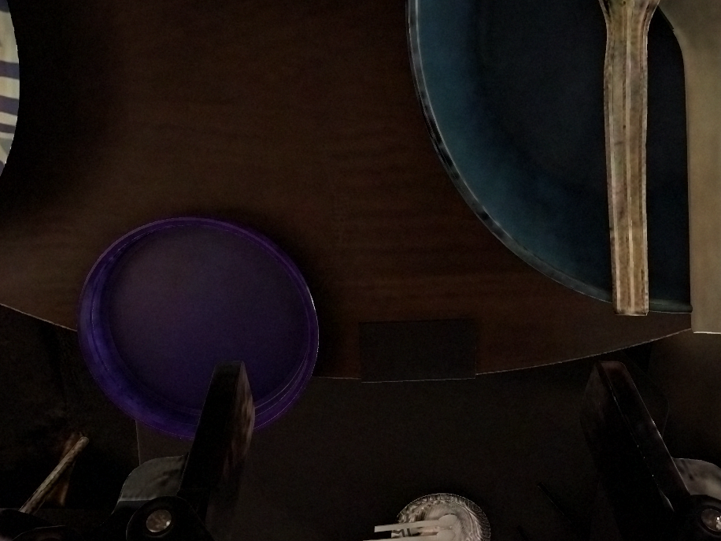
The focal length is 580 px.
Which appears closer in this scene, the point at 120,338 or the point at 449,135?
the point at 449,135

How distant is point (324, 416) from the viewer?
1.007 metres

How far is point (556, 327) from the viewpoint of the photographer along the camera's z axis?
244mm

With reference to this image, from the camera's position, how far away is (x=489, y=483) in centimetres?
103.8

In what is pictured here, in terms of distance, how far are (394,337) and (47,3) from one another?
18.0 centimetres

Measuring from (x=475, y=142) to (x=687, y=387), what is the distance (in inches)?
55.39

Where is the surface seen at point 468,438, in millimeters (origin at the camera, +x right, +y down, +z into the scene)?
(190, 294, 1013)

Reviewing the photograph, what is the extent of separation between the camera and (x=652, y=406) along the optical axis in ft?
3.260

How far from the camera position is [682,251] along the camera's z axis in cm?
19.4

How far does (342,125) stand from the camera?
223 millimetres

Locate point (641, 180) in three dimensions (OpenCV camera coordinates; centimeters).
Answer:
(8.5, -2.7, 17.5)

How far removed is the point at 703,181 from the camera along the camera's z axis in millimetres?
175

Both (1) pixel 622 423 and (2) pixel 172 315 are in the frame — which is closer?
(1) pixel 622 423

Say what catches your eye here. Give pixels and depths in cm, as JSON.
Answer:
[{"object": "white spoon", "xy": [444, 520], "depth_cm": 104.5}, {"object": "beige fork", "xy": [624, 27], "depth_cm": 17.8}, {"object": "purple jar lid", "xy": [217, 276], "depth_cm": 23.7}, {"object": "beige spoon", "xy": [696, 16], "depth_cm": 19.1}]

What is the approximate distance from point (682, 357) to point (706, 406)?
0.463ft

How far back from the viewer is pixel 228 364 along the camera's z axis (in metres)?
0.139

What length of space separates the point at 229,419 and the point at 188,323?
126mm

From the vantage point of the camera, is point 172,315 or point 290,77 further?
point 172,315
